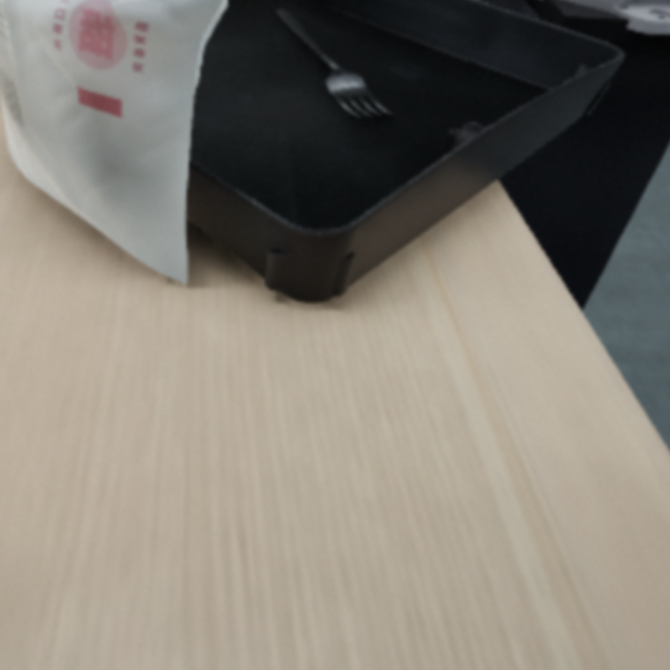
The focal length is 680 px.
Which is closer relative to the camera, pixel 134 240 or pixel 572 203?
pixel 134 240

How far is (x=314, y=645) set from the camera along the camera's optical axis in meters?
0.197

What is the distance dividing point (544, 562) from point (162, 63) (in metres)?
0.190

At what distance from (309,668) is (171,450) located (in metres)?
0.071

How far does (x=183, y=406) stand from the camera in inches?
9.33

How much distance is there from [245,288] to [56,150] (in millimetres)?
95

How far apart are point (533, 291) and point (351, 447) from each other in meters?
0.118

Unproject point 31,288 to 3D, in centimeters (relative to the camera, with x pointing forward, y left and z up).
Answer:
(25.9, 12.3, 1.8)

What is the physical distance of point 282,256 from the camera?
0.260m

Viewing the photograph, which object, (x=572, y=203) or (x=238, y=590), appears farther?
(x=572, y=203)

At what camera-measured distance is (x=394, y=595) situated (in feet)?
0.691

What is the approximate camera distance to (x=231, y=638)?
0.193m

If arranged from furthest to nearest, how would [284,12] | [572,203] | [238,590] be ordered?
[572,203]
[284,12]
[238,590]

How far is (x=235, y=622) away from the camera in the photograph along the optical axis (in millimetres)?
196

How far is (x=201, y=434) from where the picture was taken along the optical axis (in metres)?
0.231

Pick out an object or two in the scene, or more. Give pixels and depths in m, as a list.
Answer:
- silver fork [355, 88]: 0.401 m

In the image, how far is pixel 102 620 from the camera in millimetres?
188

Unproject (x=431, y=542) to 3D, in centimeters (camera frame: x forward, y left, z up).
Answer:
(22.3, -2.5, -5.7)
